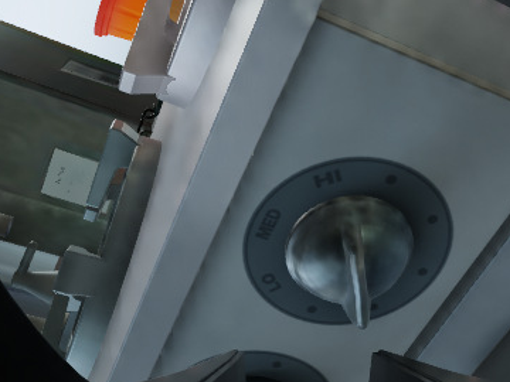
**Quick one: lateral offset from the jaws to pixel (x=383, y=326)?**
Right: 2.6 cm

**Quick one: gripper-relative move to pixel (x=462, y=207), all three components?**
Right: 4.5 cm, up: 0.9 cm and forward: 4.8 cm

**Please report the left/right offset of pixel (x=391, y=263) from the gripper.**
Right: 2.4 cm

**Measured only along the gripper's pointing direction, how far away from the fingertips is pixel (x=383, y=326)?**
About 4.8 cm

